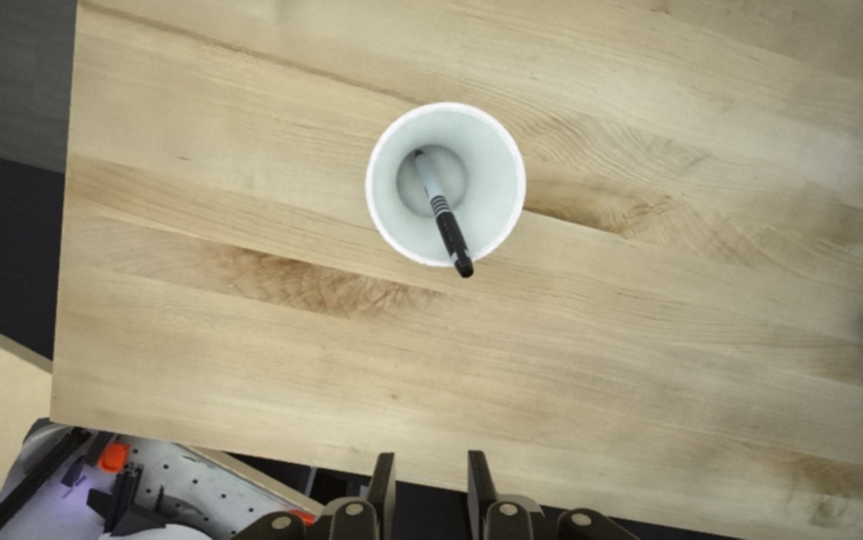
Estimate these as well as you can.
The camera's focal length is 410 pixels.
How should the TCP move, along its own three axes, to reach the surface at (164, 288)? Move 21.9cm to the left, 6.5cm up and 17.6cm forward.
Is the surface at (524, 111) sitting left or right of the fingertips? Easy: right.
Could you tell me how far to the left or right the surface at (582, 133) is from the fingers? Around 12.2cm to the right.
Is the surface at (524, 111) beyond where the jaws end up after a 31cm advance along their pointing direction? No
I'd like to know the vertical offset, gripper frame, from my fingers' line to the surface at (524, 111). Offset is 20.5cm up.
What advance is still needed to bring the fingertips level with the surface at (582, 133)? About 17.2cm, forward only.
